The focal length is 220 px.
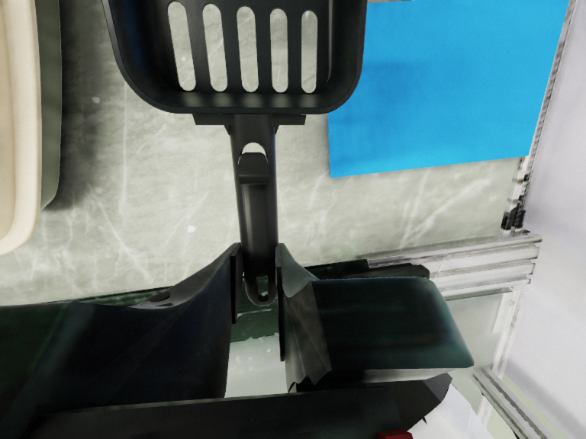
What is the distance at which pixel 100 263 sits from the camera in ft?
0.929

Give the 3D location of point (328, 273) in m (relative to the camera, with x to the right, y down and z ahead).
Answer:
(0.051, 0.078, 0.318)

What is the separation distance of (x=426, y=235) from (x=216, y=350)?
0.315 metres

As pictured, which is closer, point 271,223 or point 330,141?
point 271,223

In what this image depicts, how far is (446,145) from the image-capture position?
269 mm

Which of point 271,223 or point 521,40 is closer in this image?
point 271,223

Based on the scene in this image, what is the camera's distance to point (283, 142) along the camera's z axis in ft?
0.836

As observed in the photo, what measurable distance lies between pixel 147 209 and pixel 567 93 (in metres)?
0.550

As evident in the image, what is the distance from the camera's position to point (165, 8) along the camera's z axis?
0.334 ft

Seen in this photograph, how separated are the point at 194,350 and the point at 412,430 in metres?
0.182

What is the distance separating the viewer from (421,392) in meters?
0.157

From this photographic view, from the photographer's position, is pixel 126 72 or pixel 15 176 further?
pixel 15 176

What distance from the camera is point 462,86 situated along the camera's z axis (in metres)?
0.248

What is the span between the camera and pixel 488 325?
1.270 ft

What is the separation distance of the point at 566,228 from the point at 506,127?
0.174 meters

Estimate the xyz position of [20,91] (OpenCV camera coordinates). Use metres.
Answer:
(-0.200, -0.095, 0.164)

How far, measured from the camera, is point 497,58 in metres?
0.242
